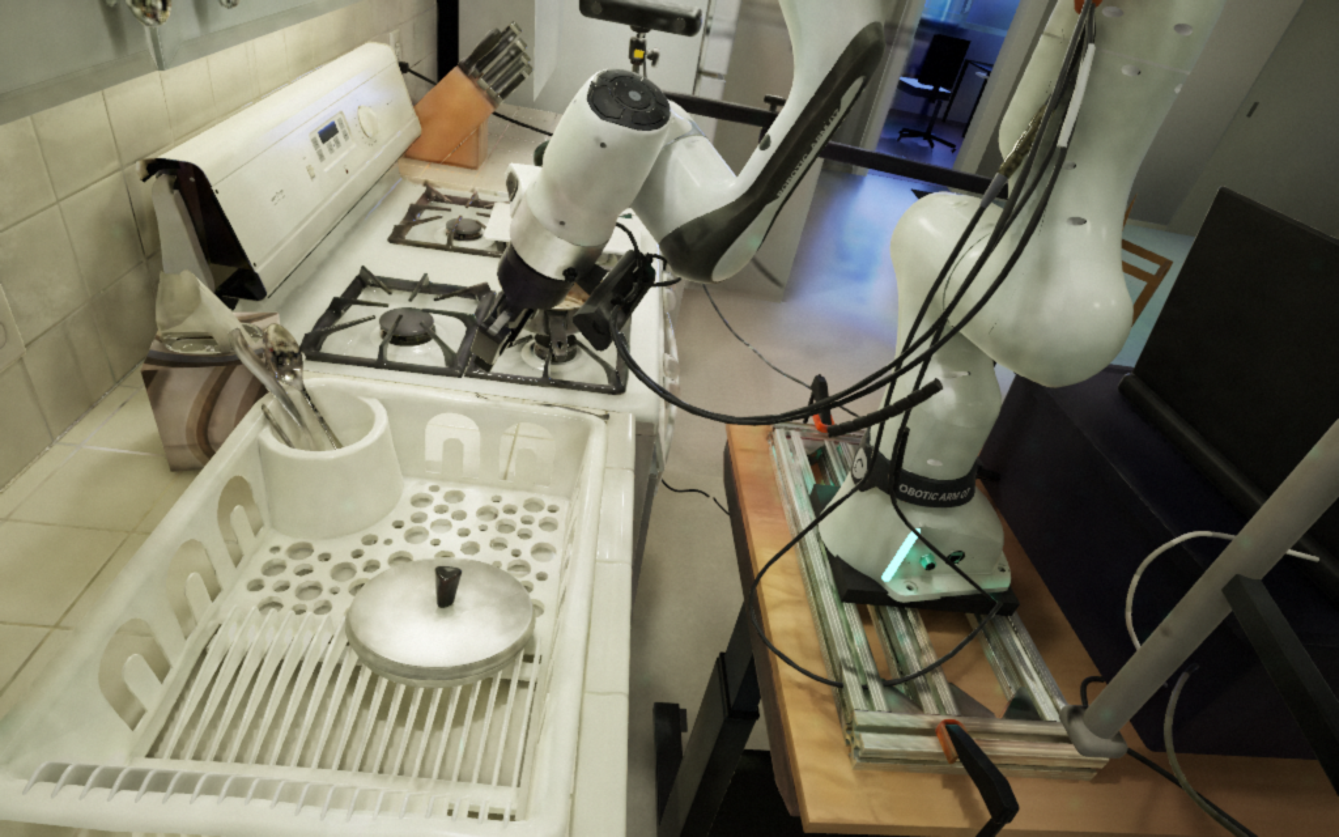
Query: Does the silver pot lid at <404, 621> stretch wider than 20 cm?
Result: no
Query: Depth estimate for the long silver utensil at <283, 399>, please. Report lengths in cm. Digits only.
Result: 71.2
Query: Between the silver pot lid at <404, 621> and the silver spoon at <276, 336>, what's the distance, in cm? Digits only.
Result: 32.8
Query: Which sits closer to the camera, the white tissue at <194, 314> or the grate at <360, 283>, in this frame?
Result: white tissue
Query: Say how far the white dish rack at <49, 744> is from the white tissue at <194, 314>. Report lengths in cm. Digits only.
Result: 40.2
